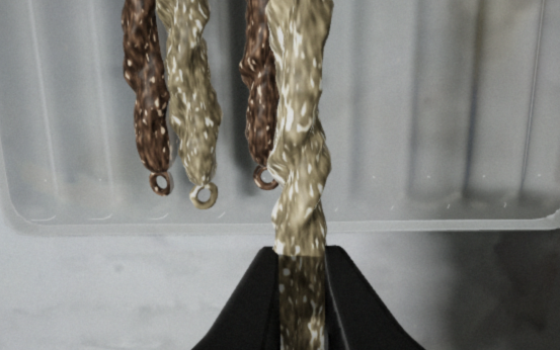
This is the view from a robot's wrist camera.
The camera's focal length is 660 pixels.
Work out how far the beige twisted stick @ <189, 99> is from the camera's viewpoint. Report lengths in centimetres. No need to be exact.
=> 15 centimetres
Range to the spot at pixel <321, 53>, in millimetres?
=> 98 millimetres
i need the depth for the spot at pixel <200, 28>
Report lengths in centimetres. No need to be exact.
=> 14 centimetres
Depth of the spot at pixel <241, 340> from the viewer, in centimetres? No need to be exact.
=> 8 centimetres
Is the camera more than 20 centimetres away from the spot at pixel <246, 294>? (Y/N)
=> N
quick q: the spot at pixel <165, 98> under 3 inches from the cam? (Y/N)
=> N
